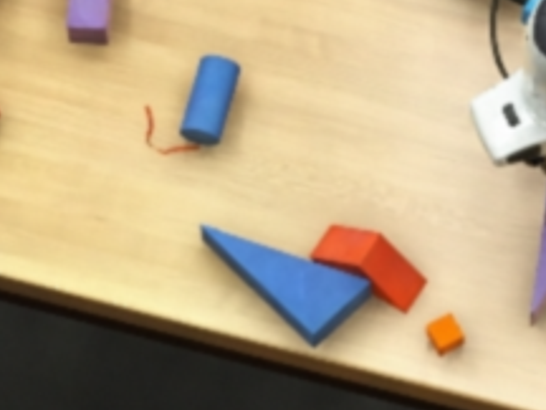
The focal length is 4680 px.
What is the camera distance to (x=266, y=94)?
4.321 meters

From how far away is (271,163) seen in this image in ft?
14.093

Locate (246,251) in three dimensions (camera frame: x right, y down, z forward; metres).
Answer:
(-0.024, 0.042, 4.224)

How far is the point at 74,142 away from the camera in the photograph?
14.135ft

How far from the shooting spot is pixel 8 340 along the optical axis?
531.6cm

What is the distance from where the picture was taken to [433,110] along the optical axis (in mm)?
4310

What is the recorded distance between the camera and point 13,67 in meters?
4.338

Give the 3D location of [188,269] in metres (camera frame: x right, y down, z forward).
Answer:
(-0.077, 0.059, 4.260)

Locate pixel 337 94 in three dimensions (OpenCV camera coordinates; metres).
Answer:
(0.059, -0.101, 4.319)

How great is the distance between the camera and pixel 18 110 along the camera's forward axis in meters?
4.322

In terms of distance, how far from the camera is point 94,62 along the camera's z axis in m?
4.338

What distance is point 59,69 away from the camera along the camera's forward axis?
4336 mm
